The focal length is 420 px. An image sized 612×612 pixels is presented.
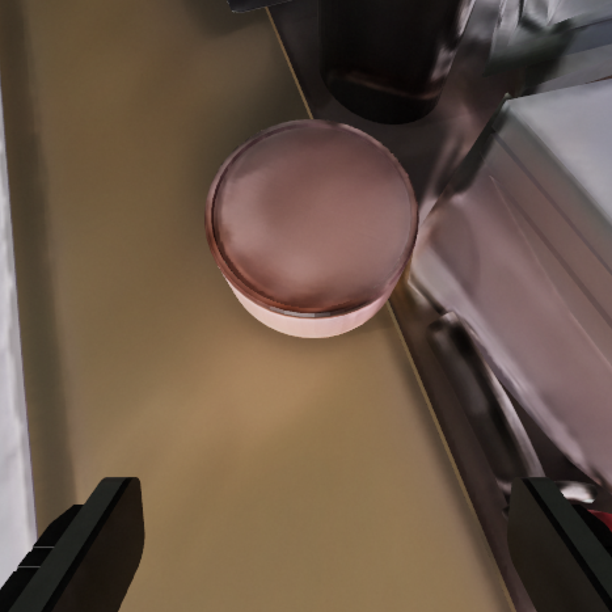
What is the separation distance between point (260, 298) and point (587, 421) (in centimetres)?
13.9

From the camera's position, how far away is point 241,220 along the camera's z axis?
0.552ft

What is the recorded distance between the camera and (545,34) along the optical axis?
193mm

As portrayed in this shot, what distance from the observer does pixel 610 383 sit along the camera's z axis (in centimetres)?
16.1

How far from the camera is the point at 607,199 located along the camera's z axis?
0.400ft

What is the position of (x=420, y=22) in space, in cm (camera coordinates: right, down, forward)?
(4.9, -12.2, 16.3)

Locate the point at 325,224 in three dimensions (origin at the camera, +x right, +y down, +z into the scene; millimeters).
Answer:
(9, -34, 166)

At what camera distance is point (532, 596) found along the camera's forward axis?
3.74 inches

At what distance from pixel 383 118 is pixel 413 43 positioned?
53 mm

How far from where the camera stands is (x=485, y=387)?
0.622ft

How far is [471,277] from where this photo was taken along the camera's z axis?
0.190m

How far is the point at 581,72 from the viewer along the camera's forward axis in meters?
0.218
